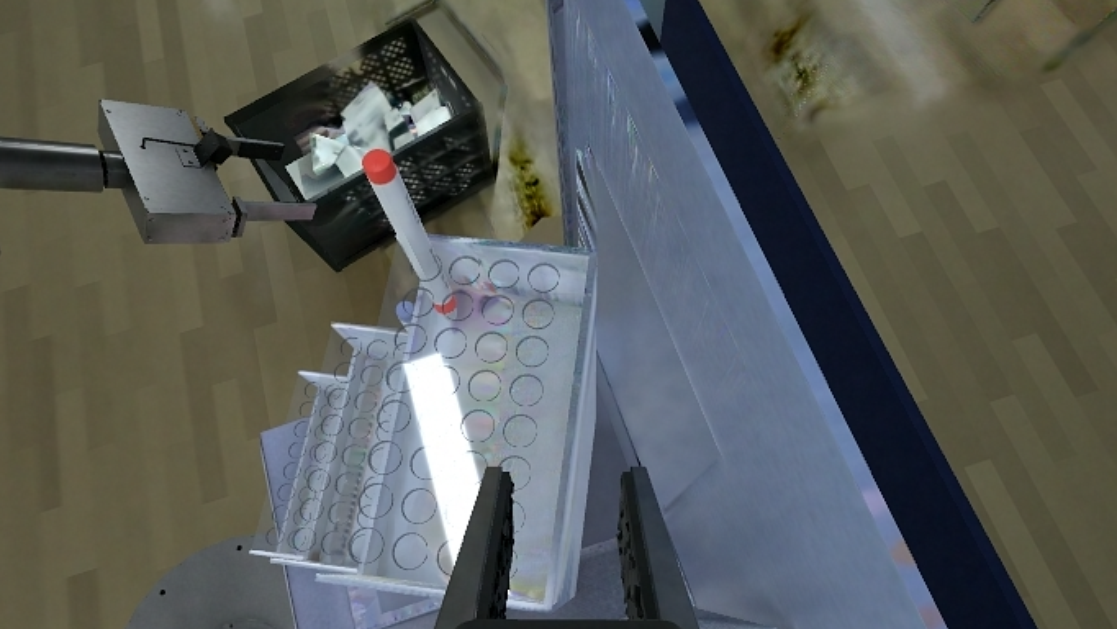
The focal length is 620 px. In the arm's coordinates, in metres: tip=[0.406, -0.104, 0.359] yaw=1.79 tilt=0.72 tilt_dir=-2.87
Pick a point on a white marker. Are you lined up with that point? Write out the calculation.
White marker: at (410, 238)
Spot straight below the gripper: (583, 557)
Offset right in the picture ≈ -0.063 m
Offset up in the picture ≈ 0.109 m
Picture right, in the arm's axes = (cos(yaw), sin(yaw)) = (cos(1.79), sin(1.79)) = (-0.217, 0.976)
Picture up, in the arm's axes = (-sin(yaw), cos(yaw)) = (-0.976, -0.217)
Move = offset right · picture right + offset up · picture up = -0.063 · (-0.217, 0.976) + 0.109 · (-0.976, -0.217) = (-0.093, -0.085) m
New position = tip + move = (0.406, -0.104) + (-0.093, -0.085) = (0.313, -0.189) m
Distance to move = √((-0.093)² + (-0.085)²) = 0.126 m
Lined up (within 0.02 m)? 0.126 ≥ 0.02, so no
